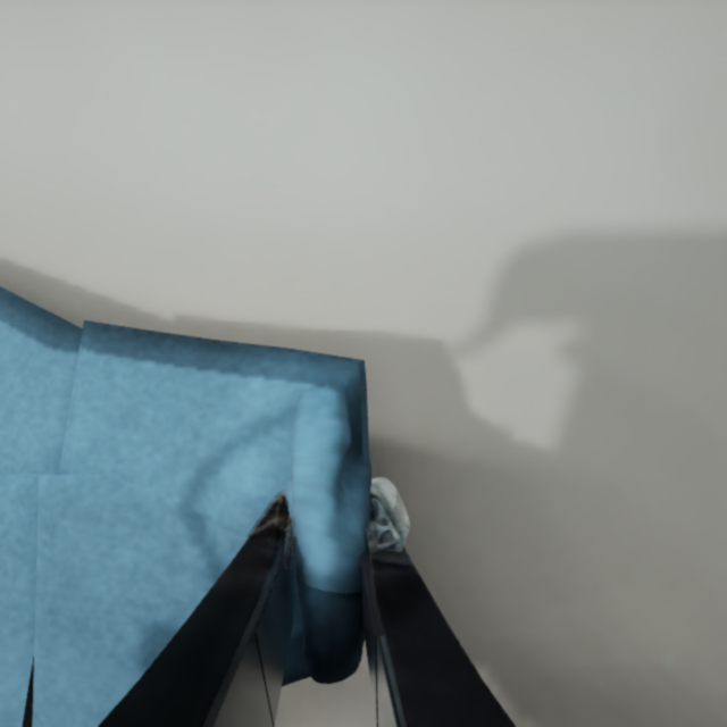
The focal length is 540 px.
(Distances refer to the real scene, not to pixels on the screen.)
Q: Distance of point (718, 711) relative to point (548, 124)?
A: Around 175mm.
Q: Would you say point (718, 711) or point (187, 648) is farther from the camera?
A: Point (718, 711).
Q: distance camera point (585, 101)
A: Around 162mm.
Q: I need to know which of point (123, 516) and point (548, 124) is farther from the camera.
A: Point (548, 124).
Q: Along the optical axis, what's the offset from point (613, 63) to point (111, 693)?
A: Around -37mm.
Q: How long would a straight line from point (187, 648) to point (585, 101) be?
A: Around 172mm.
